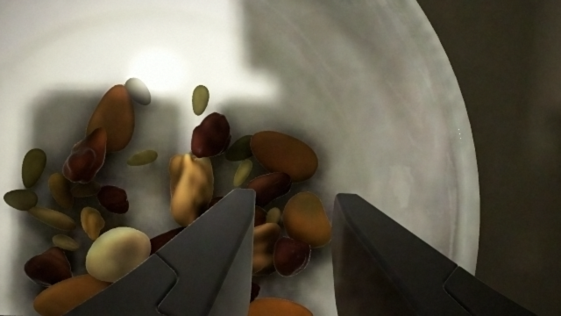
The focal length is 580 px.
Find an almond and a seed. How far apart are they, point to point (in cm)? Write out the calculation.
Almond: pixel (117, 104), depth ≈ 17.2 cm
Seed: pixel (23, 201), depth ≈ 16.8 cm
Difference across the image ≈ 3.9 cm
Depth difference = 17.2 − 16.8 = 0.4 cm
Straight-line distance = √(difference across the image² + depth difference²) = √(3.9² + 0.4²) = 3.9 cm
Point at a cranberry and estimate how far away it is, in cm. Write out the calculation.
Pixel: (88, 161)
Edges: (79, 196), (87, 135)
Apparent size = √((87 − 79)² + (196 − 135)²) = 62 px
Physical size ≈ 1.8 cm
Depth = focal length × physical size ÷ apparent size = 580 × 1.8 ÷ 62 = 16.8 cm
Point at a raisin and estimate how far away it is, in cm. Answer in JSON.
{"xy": [110, 195], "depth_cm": 17.0}
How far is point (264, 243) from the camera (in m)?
0.17
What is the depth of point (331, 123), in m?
0.17
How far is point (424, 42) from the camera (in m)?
0.13
